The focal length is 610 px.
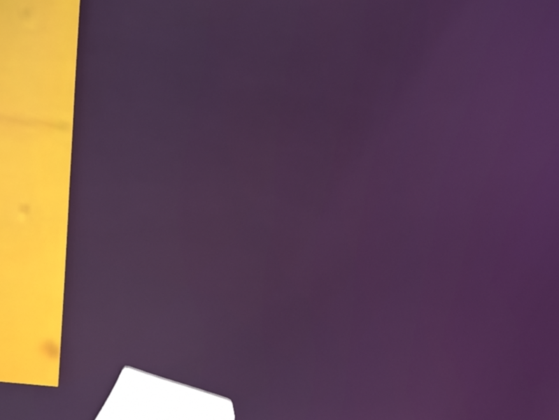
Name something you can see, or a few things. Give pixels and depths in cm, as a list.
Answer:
- yellow strip [28,273]: 17.7 cm

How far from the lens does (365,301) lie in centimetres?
19.6

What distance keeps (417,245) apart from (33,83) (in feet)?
0.391

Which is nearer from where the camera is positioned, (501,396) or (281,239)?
(281,239)

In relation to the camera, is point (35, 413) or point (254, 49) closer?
point (254, 49)

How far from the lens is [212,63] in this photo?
161mm

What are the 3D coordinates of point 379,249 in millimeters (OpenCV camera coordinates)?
(31, 12, 189)

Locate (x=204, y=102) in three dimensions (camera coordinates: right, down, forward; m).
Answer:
(-0.020, -0.029, 0.165)

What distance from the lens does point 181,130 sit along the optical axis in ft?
0.550

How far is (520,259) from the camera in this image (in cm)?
19.5

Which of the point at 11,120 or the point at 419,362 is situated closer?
the point at 11,120

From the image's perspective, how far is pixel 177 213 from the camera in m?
0.177

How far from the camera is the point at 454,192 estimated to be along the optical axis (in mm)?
183

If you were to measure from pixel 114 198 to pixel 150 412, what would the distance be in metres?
0.077

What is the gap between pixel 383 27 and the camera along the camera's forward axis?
162 millimetres

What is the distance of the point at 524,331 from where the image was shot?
206mm

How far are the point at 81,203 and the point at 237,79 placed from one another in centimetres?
5.7

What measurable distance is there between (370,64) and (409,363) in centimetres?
10.3
